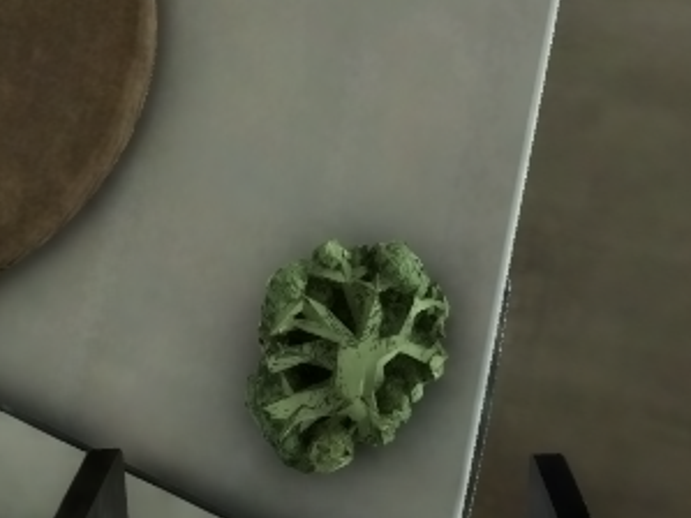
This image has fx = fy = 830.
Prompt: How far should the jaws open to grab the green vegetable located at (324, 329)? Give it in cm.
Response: about 6.4 cm

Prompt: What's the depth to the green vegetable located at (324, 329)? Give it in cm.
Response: about 22.3 cm

